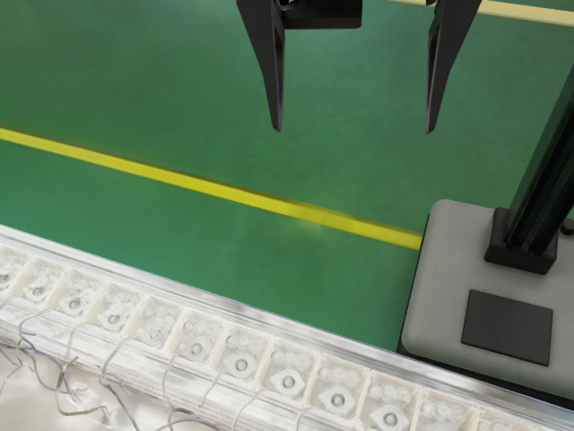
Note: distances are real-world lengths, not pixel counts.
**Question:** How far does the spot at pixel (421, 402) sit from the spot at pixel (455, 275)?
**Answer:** 96 centimeters

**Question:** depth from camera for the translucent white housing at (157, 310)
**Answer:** 56 centimeters

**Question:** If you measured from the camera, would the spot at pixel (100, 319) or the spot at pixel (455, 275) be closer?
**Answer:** the spot at pixel (100, 319)

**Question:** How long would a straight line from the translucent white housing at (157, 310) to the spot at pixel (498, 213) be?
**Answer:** 107 centimeters

